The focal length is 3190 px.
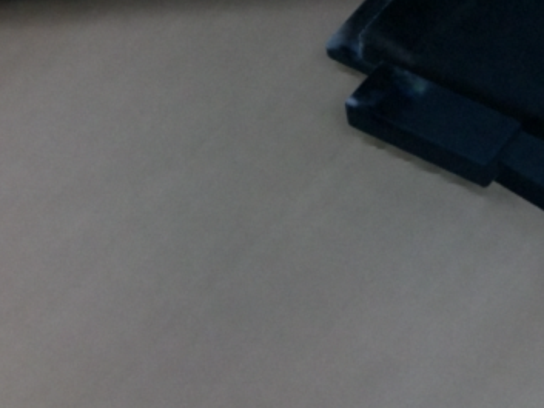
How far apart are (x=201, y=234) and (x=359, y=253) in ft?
0.08

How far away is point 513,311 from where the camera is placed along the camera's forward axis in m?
0.47

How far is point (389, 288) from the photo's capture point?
0.48 metres

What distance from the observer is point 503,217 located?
486 millimetres

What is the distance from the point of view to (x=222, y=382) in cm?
47.2

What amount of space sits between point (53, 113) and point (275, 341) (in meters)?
0.06

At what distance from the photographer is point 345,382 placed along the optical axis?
47.0cm

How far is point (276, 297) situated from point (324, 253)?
0.01 metres

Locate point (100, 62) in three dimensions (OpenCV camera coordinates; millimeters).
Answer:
(-28, -23, 515)

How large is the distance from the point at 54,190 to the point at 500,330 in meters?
0.08

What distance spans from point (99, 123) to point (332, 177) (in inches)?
1.56

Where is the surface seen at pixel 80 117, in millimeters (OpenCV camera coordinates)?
(-30, -14, 508)

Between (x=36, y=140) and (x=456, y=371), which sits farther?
(x=36, y=140)

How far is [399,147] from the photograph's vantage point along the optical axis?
19.39 inches

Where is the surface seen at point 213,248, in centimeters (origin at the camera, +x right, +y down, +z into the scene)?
(-0.9, 0.7, 48.8)

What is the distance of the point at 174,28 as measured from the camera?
518 mm

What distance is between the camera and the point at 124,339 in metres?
0.48

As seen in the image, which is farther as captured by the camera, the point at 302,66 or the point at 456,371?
the point at 302,66

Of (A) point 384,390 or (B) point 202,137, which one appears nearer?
(A) point 384,390

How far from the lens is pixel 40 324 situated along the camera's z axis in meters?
0.48
